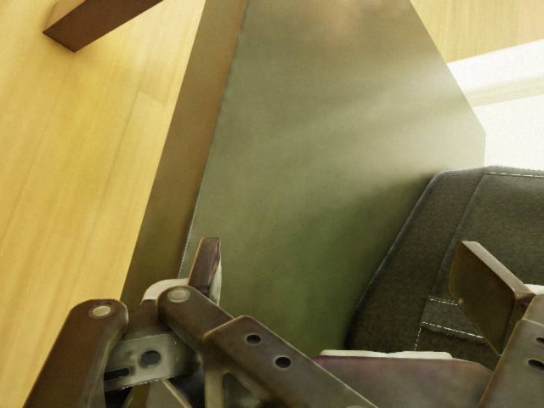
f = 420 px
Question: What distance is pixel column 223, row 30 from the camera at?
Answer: 27.7 cm or so.

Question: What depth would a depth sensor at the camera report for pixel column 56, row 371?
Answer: Estimated at 8.2 cm.

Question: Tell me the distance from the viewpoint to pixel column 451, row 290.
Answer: That's 15.9 cm.

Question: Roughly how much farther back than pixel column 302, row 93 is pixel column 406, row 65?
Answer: Pixel column 406, row 65 is 15.4 cm farther back.

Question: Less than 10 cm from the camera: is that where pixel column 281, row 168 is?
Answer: no

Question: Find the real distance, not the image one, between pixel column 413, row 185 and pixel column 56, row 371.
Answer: Straight line: 43.7 cm.

